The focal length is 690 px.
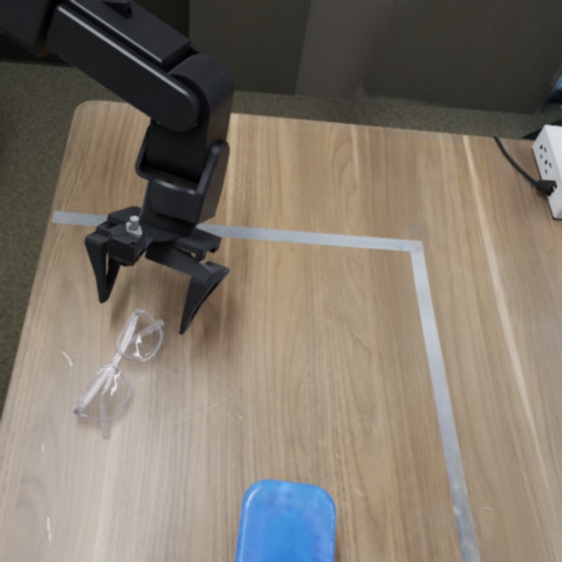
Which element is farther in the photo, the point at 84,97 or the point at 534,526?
the point at 84,97

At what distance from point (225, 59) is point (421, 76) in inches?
25.88

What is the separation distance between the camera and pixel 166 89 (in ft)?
1.928

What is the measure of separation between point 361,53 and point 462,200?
1415 millimetres

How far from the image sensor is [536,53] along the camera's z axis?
2.231 meters

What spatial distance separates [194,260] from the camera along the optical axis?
65.5 cm

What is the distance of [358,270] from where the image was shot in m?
0.855

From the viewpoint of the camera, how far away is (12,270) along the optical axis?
1813 millimetres

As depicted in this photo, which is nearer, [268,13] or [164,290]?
[164,290]

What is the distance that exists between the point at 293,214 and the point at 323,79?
5.013 ft

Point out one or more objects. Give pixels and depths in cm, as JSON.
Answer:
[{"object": "clear glasses", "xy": [144, 345], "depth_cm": 73.1}]

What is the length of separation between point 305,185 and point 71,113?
4.849 ft

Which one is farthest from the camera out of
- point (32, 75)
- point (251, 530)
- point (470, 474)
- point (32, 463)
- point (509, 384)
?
point (32, 75)

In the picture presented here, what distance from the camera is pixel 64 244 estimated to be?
822 mm

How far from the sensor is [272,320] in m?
0.797

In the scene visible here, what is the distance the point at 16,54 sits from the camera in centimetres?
223.2

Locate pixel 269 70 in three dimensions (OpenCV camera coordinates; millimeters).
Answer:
(-39, -692, 2260)

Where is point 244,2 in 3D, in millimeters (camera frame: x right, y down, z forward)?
(-109, -833, 2053)
